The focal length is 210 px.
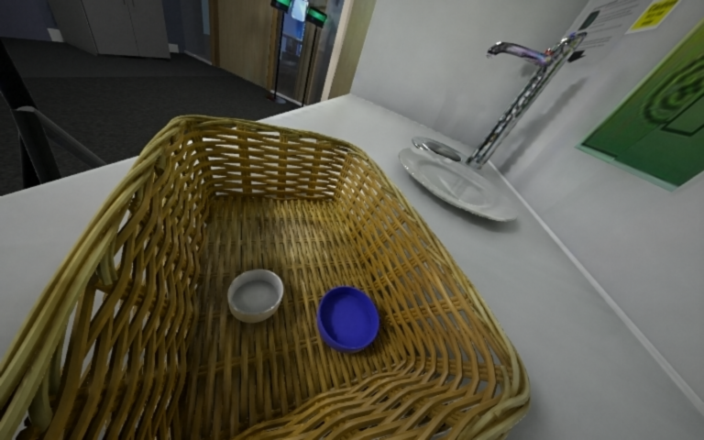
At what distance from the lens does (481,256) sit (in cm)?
26.9

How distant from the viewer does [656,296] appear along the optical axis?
0.822ft

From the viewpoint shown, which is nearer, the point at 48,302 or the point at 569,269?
the point at 48,302

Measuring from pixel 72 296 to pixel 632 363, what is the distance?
40.8 centimetres

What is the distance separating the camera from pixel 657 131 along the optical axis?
316 millimetres

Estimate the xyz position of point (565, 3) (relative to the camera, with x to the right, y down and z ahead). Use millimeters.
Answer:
(607, -617, 605)

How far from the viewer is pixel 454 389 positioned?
0.320ft

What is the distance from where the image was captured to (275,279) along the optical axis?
0.137 m

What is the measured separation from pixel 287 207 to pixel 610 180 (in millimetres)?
513

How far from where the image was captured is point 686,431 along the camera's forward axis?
17.3cm

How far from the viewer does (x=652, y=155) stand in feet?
1.018

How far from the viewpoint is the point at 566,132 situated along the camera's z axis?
480 millimetres

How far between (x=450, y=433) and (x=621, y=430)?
202 millimetres

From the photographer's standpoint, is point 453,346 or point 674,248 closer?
point 453,346

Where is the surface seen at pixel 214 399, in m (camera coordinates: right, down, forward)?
(-0.063, 0.081, 0.096)

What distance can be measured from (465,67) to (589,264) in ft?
2.355

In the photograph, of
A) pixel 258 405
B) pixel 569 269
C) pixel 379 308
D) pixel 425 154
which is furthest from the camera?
pixel 425 154
